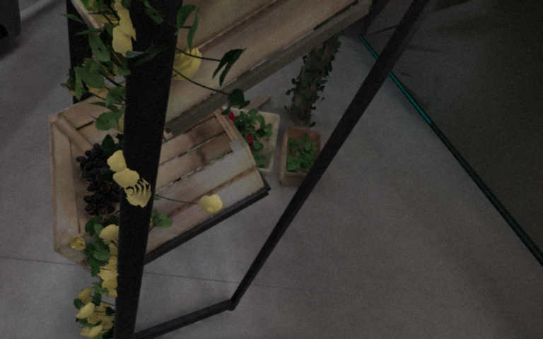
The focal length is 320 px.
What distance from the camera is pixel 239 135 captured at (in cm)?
62.6

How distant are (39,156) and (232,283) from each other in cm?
91.5

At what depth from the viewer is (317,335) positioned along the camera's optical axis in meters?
1.130

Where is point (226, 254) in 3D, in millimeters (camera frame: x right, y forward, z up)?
(-173, 1245, -329)

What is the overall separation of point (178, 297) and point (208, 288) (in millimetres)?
107

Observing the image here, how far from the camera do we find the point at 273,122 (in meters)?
1.976

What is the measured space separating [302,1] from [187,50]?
18.1 cm

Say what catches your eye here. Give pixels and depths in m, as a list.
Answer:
- flower garland (115,18): 0.340 m

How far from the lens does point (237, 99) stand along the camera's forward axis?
0.293 meters

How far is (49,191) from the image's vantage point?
3.878 ft

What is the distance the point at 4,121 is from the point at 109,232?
3.943ft

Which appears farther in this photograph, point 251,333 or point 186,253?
point 186,253

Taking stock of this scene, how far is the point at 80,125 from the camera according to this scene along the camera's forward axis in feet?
2.811

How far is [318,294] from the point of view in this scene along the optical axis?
1.258 metres

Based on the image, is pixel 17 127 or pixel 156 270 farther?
pixel 17 127

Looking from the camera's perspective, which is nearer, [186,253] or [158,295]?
[158,295]

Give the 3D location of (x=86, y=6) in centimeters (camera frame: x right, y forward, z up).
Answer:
(-30.7, 53.5, 27.1)

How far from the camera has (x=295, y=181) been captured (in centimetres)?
166.0
